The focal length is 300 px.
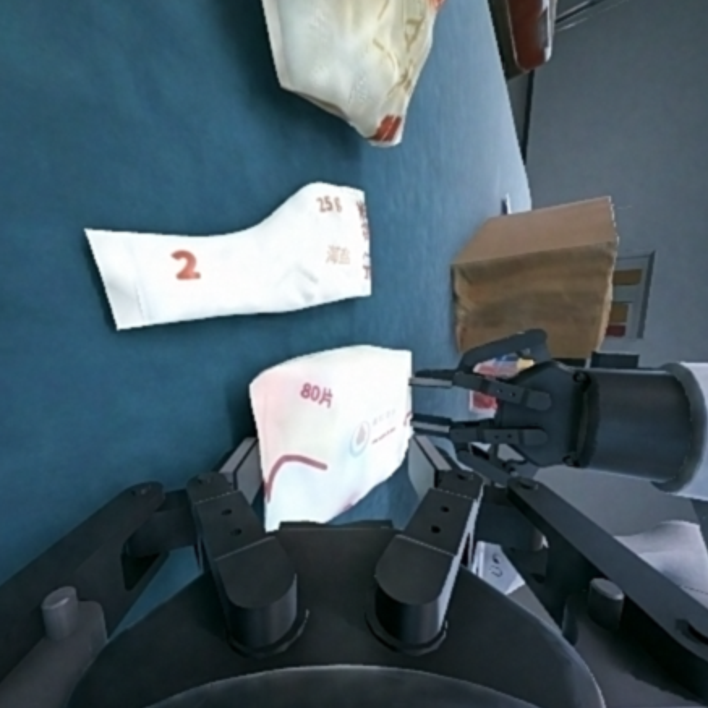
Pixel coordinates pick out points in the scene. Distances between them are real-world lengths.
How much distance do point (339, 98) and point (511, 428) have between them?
0.767 ft

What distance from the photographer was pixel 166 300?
0.333ft

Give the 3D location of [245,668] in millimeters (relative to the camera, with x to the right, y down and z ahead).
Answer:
(-17, 50, 43)

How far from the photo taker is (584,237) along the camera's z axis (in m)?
0.340

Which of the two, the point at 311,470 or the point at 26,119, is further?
the point at 311,470

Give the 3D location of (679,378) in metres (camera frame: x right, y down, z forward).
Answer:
(0.206, 0.019, 0.205)

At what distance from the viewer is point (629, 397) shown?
0.199 metres

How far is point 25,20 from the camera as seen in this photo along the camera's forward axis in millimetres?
83

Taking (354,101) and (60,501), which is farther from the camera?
(354,101)

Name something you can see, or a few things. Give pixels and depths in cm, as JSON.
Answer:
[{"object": "white wet wipes pack", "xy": [332, 456], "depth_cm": 15.8}, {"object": "white snack bag", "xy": [326, 258], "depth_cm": 16.5}]

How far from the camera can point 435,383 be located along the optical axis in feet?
0.863

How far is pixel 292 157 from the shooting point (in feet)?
0.545

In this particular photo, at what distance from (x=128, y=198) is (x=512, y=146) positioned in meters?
0.809

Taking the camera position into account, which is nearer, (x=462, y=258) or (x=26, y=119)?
(x=26, y=119)

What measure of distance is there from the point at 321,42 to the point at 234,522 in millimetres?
173

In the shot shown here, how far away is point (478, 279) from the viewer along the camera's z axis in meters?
0.385

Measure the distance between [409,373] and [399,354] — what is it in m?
0.045

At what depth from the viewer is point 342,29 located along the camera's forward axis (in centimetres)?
13.2
